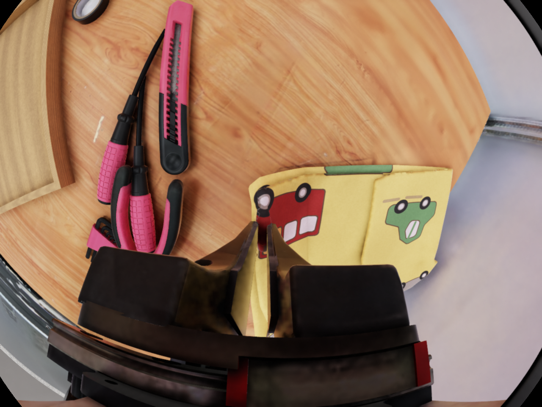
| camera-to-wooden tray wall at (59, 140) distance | 0.14 meters |
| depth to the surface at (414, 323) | 0.24 meters |
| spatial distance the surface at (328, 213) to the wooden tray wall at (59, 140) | 0.28 meters |
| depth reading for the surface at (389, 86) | 0.19 meters |
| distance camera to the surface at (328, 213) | 0.21 meters |
